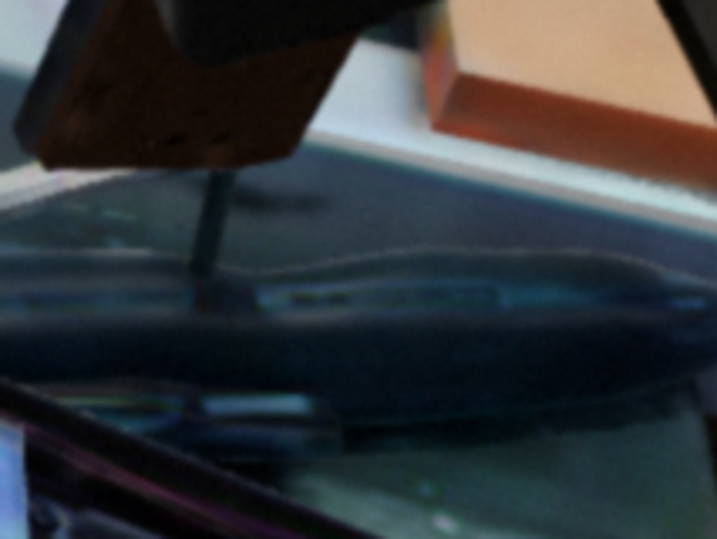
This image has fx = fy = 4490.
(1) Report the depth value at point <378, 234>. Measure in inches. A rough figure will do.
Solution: about 44in
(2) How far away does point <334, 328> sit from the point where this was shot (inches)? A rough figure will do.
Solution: about 41in
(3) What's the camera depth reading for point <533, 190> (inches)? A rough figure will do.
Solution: about 44in
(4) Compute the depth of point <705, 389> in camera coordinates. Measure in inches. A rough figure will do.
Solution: about 46in
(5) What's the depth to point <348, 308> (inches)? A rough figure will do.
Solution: about 41in
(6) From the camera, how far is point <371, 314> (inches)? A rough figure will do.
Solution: about 41in
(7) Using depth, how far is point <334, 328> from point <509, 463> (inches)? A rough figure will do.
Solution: about 3in
